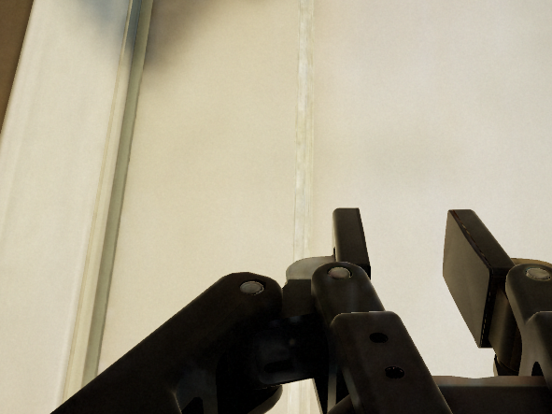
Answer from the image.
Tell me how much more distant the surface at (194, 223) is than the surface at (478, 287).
8.0 inches

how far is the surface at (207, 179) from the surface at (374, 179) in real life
4.1 inches

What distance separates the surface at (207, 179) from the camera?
13.9 inches

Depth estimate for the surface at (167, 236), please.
13.3 inches

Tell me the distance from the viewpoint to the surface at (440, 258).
14.0 inches

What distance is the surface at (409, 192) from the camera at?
14.6 inches

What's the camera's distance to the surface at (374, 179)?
14.7 inches

